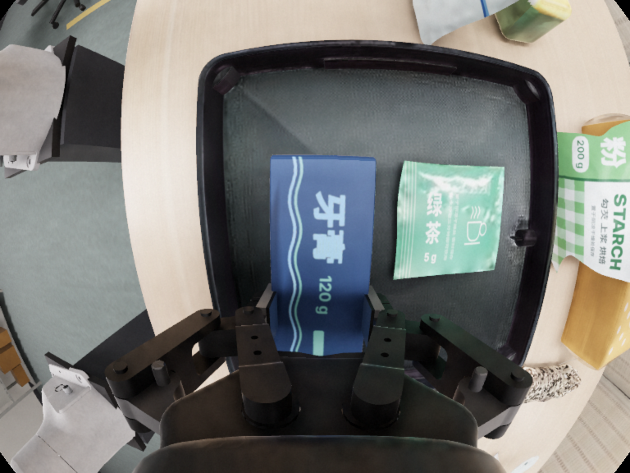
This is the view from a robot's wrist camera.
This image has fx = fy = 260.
Operator: Distance from camera: which is greater, the dark blue box near (309, 187) or the green sachet near (436, 218)? Tell me briefly.
Robot: The green sachet lies farther out.
Operator: Measure the straight-line distance from the dark blue box near (309, 187) to the green sachet near (436, 218). No need to be exact. Tell me briefly.
Robot: It's about 11 centimeters.
Operator: I'd like the distance from the camera to point (319, 468). No need to be exact. Tell me briefly.
Robot: Around 2 centimeters.
